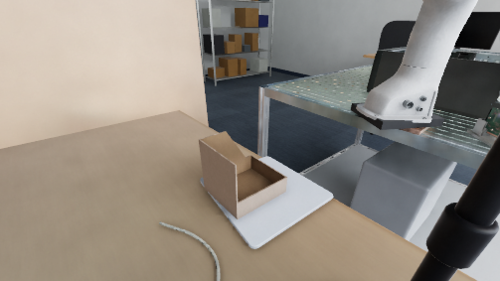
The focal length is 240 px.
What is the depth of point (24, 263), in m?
0.392
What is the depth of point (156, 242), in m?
0.433
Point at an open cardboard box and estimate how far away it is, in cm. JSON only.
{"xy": [221, 160], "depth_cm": 44.1}
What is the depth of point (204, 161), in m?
0.505
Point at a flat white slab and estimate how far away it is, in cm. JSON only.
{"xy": [289, 211], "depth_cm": 49.6}
